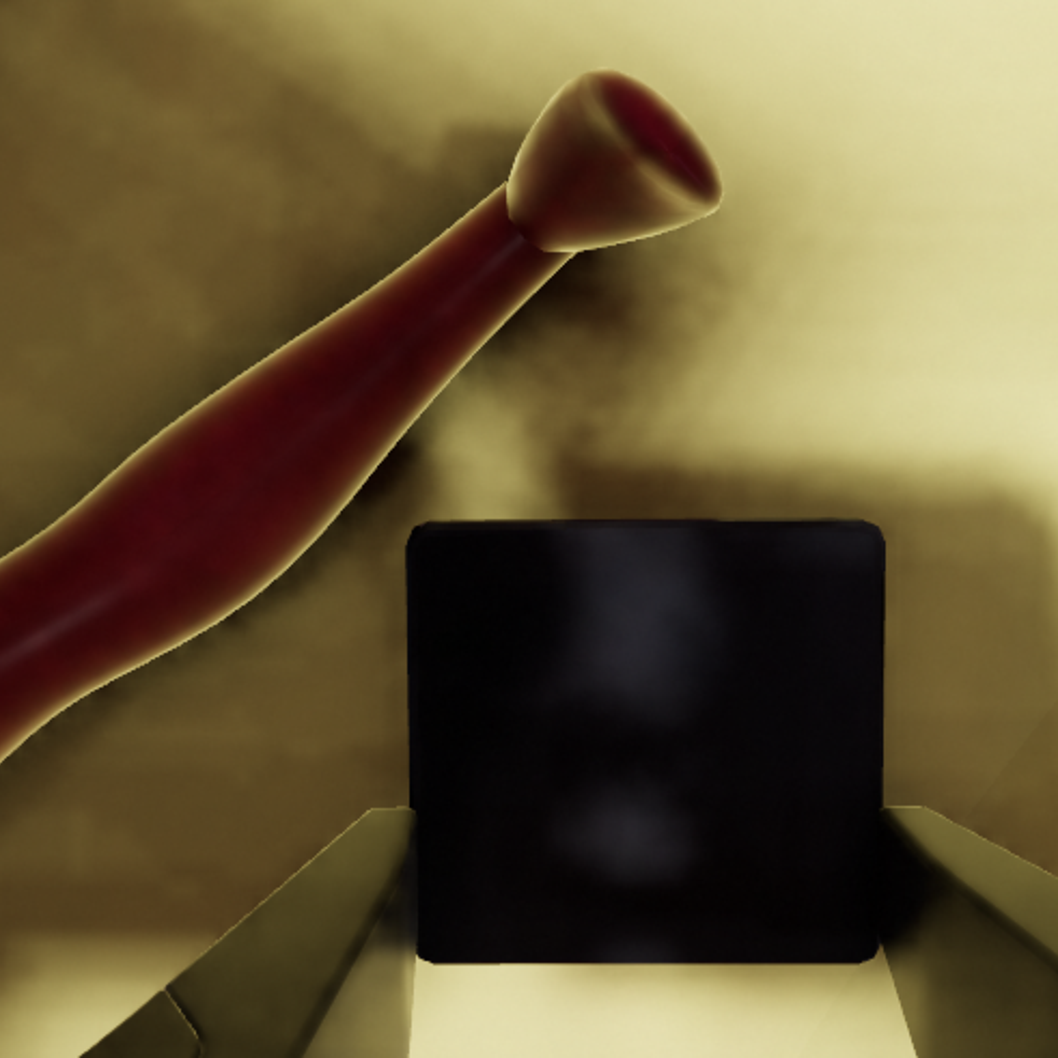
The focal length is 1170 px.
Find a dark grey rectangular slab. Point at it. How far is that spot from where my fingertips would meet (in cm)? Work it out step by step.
Where the fingertips would meet: at (628, 864), depth ≈ 10.6 cm
Dark grey rectangular slab: at (582, 701), depth ≈ 10.3 cm
Forward = object depth − fingertip depth = 10.3 − 10.6 = -0.3 cm
Right of the fingertips ≈ -0.4 cm
Down from the fingertips ≈ -1.5 cm
Distance = √(forward² + right² + down²) = √((-0.3)² + (-0.4)² + (-1.5)²) = 1.6 cm
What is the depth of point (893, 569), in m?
0.14
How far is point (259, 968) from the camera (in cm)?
7.4
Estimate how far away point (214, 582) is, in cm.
12.4
